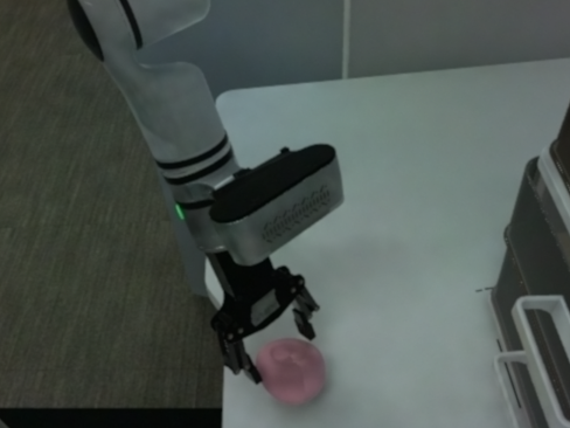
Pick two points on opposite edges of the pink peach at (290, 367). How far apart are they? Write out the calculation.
Real size ≈ 6.5 cm
Edge pixels: (290, 337), (290, 404)
Apparent size = 404 - 337 = 67 px
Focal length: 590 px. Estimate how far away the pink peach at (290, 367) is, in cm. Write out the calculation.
Depth = focal length × real size / apparent size = 590 × 6.5 / 67 = 57.2 cm
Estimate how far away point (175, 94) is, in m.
0.389
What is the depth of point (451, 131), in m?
0.788
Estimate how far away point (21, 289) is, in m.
1.681
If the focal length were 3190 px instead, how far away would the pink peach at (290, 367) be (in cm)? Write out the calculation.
Depth = focal length × real size / apparent size = 3190 × 6.5 / 67 = 309.5 cm
